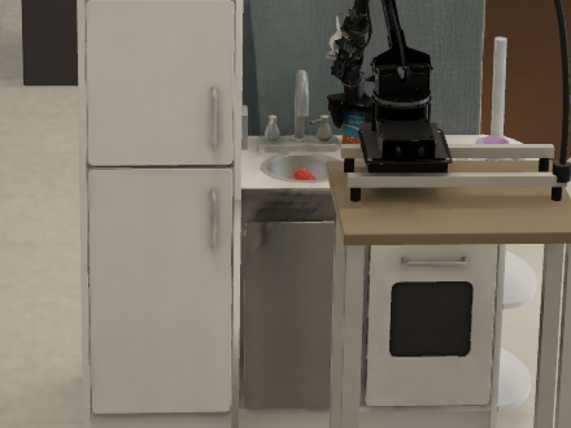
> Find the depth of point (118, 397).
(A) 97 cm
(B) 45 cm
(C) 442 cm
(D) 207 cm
C
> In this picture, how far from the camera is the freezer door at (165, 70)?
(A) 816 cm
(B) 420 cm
B
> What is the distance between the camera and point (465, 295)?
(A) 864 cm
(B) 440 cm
B
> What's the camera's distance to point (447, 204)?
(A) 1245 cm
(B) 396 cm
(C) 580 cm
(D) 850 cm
B
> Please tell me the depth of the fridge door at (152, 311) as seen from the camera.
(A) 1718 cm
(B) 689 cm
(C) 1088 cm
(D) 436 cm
D
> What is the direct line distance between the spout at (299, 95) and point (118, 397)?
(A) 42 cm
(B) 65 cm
B
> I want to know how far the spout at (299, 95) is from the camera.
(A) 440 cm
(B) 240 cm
A
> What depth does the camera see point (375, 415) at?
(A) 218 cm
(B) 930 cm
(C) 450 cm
C
